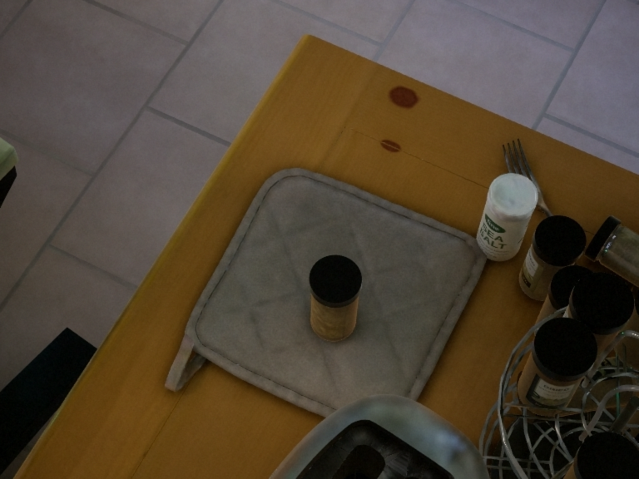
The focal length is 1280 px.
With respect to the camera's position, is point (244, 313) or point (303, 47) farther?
point (303, 47)

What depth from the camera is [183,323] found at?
1.120 metres

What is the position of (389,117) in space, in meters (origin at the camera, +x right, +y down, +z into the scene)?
(0.067, -0.116, 1.222)

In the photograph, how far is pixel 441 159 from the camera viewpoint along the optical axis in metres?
1.202

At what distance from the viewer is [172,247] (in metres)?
1.155

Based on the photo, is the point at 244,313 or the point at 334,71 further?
the point at 334,71

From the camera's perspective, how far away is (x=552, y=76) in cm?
229.8

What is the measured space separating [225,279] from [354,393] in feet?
0.510

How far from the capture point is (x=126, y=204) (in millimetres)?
2171

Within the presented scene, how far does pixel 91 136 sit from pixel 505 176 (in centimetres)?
127.8

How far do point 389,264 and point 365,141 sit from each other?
135mm

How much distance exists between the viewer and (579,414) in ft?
3.530

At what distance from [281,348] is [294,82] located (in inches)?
11.09

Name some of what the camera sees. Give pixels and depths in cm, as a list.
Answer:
- white cylinder container [507, 236]: 110.7 cm
- grey pot holder [412, 320]: 111.5 cm
- spice rack [531, 448]: 91.8 cm

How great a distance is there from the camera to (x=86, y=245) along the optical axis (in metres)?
2.134

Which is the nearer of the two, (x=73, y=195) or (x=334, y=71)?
(x=334, y=71)

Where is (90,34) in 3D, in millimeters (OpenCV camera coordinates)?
(-418, -374, 2336)

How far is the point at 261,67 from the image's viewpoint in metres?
2.304
